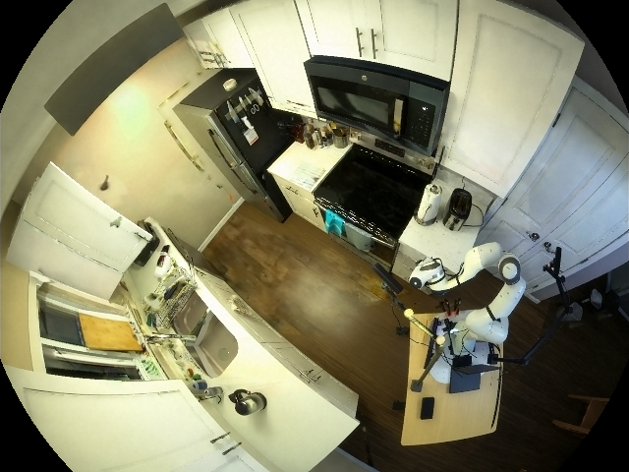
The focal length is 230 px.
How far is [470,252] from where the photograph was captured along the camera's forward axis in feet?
2.957

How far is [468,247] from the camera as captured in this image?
1.348m

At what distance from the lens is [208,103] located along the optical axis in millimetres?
1452

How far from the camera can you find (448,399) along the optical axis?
102.5cm

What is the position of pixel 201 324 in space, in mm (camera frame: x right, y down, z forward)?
(-870, 680, 1568)

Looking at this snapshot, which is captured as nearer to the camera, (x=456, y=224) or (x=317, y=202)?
(x=456, y=224)

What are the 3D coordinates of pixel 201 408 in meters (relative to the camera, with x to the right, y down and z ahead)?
(-0.549, 0.841, 0.821)

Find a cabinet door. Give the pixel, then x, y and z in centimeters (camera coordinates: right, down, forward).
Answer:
(497, 126), at (77.7, -46.4, 69.2)

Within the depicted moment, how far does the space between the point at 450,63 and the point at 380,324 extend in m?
2.146

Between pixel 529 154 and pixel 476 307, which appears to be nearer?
pixel 529 154

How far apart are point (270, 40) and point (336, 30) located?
497mm

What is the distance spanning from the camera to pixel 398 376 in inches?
72.68

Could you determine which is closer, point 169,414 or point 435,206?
point 169,414

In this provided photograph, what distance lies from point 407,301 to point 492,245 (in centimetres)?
146.1

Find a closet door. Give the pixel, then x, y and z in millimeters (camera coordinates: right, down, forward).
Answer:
(533, 208), at (1511, -187, 1095)

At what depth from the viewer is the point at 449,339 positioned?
118.5cm

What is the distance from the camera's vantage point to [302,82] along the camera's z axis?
4.098ft

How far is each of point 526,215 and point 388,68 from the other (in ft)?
4.575

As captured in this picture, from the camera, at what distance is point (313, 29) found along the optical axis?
83.2 cm
